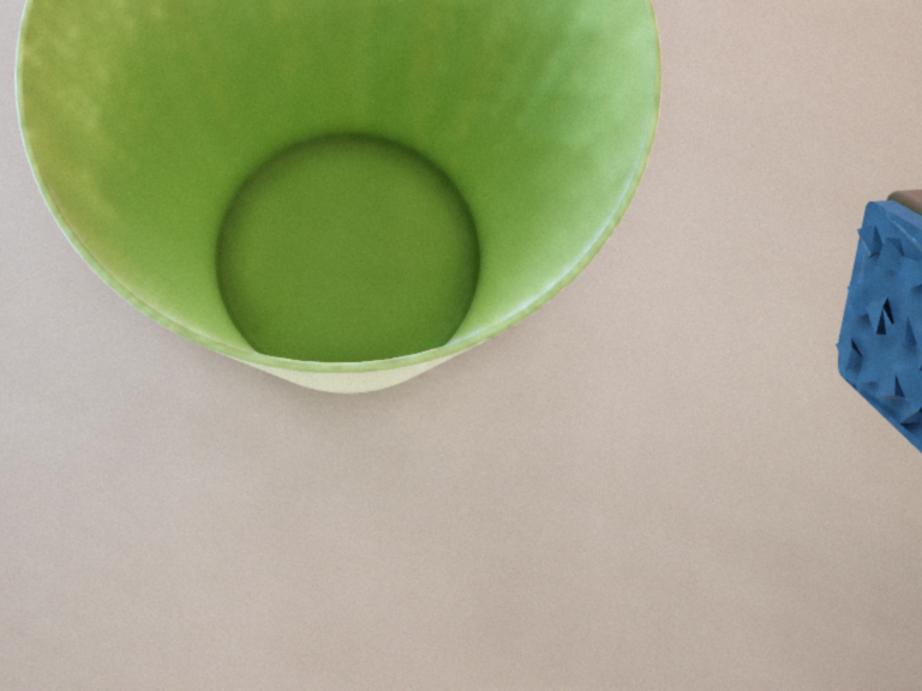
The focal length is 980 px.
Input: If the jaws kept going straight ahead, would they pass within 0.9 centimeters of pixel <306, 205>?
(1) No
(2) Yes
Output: (1) No
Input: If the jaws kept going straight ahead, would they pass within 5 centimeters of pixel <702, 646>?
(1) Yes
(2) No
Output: (2) No
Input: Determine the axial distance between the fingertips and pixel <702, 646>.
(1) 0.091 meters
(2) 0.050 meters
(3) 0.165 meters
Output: (2) 0.050 meters
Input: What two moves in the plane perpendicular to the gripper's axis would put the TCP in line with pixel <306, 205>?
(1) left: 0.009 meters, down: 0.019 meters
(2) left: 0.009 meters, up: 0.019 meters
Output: (1) left: 0.009 meters, down: 0.019 meters
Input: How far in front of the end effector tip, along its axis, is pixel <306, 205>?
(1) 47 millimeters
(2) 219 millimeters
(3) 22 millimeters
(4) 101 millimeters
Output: (4) 101 millimeters
